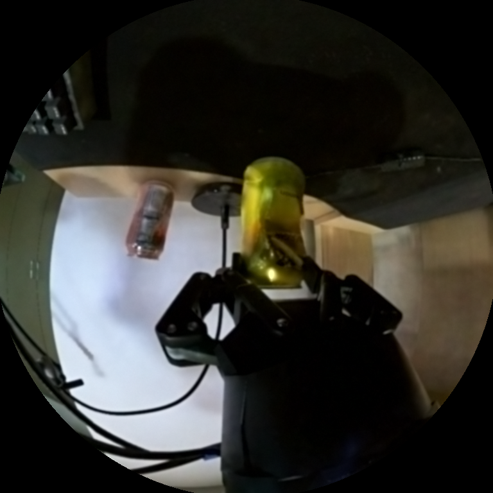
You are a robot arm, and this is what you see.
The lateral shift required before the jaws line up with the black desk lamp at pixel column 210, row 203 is 7.9 centimeters left.
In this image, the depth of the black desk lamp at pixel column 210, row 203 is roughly 28.4 centimeters.
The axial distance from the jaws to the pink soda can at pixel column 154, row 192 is 8.9 centimeters.
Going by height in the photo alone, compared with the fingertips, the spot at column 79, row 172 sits higher.
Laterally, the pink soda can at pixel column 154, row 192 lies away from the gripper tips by 15.7 centimeters left.
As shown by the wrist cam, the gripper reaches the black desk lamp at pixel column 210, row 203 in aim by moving up.
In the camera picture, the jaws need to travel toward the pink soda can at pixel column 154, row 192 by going up.
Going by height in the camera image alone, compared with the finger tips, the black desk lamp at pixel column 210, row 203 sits higher.
